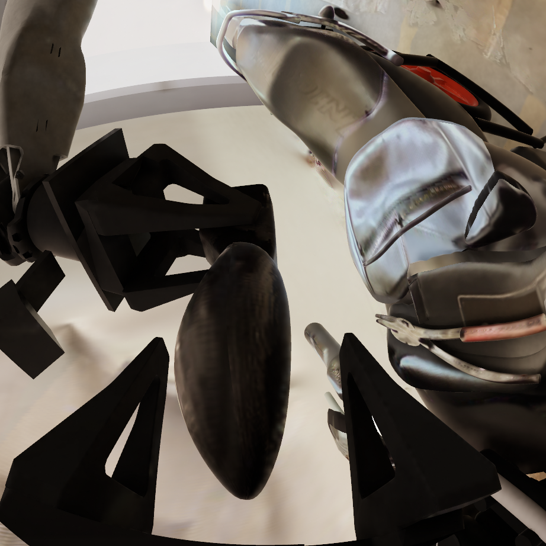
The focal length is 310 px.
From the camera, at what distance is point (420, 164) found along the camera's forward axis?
1.183 ft

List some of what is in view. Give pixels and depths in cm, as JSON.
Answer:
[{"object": "glossy motorcycle accessory", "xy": [247, 424], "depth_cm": 8.0}]

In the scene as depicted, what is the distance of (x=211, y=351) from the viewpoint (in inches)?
3.63

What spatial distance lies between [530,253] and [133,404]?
1.072 ft

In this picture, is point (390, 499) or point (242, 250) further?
point (242, 250)

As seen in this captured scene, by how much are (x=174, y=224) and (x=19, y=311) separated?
8.4 cm

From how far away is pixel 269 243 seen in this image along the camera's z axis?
14.1 cm

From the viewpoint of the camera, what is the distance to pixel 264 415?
0.08 meters

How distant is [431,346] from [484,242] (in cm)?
13.1

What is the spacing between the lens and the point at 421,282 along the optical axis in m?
0.32

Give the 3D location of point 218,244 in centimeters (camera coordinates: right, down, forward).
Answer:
(-2.5, -1.3, 14.3)

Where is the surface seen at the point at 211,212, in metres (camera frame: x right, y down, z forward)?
(-0.029, -0.028, 0.142)

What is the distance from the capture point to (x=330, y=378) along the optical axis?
0.37 m

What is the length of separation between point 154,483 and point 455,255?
324mm

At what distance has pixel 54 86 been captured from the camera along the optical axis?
0.18 meters

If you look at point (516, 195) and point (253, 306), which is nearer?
point (253, 306)

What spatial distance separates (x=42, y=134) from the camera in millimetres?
182

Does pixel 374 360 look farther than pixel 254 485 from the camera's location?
Yes
